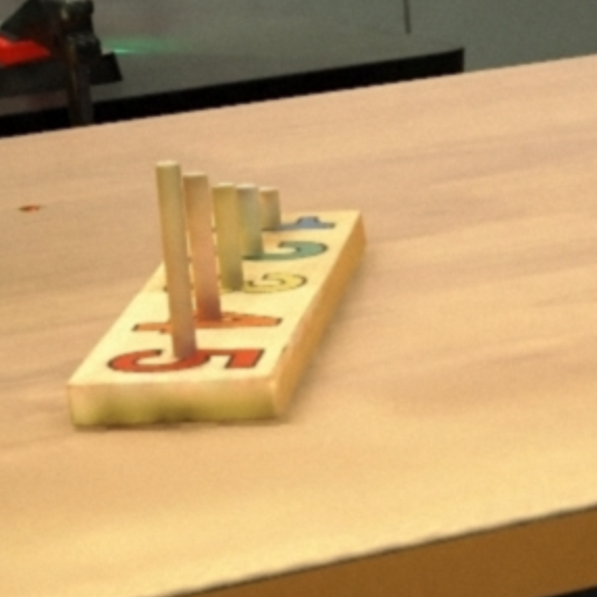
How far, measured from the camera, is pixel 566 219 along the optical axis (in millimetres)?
1054

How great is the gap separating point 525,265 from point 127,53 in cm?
53.0

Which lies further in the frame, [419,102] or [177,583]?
[419,102]

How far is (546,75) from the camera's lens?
1354mm

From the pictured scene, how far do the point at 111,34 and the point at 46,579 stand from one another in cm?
86.9

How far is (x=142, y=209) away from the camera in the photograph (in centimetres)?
112.4

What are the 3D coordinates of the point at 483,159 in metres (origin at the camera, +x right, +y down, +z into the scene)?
(0.068, -0.051, 1.173)

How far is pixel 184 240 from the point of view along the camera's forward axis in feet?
2.77

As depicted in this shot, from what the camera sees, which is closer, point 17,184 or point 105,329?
point 105,329

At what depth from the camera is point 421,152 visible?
1.19 m

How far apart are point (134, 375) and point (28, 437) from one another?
0.03m

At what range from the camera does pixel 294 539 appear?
28.49 inches

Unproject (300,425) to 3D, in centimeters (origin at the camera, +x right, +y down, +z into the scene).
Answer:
(0.1, 3.2, 82.1)

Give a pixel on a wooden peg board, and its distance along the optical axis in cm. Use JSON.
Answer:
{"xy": [154, 367], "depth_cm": 84.2}

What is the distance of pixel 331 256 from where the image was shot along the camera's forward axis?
964mm

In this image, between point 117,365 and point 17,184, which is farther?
point 17,184

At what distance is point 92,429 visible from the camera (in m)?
0.83

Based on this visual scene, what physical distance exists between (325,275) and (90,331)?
0.07 m
